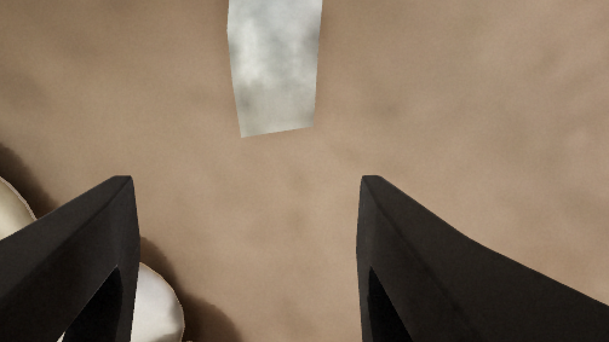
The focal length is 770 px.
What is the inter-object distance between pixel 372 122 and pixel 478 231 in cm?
4.2

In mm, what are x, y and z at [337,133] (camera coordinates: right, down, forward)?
(8, -9, 179)

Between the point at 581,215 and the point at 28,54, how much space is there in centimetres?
13.6

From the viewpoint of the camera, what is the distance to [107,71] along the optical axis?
169mm

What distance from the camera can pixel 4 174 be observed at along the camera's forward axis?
184mm

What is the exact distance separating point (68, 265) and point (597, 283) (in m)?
0.163

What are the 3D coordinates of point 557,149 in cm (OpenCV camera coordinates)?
(5.9, -0.5, 18.3)

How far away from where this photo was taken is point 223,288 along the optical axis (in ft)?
0.672

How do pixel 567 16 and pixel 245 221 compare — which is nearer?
pixel 567 16

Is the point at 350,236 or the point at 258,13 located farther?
the point at 350,236

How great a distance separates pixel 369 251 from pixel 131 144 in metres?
0.093

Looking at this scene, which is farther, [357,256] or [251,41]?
[251,41]

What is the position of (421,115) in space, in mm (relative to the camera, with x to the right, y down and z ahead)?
(27, -13, 177)

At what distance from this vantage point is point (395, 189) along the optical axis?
0.340 feet

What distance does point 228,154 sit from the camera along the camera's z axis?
0.182 meters

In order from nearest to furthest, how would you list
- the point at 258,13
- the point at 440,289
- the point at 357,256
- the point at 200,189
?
1. the point at 440,289
2. the point at 357,256
3. the point at 258,13
4. the point at 200,189

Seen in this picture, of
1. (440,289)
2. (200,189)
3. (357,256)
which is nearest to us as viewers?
(440,289)

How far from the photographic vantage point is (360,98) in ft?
0.571

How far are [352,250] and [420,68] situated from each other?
0.053 m

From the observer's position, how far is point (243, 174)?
0.185 meters

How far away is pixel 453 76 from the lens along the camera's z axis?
172 millimetres

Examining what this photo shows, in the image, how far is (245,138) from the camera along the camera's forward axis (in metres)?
0.179

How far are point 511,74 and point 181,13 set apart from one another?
7.3cm
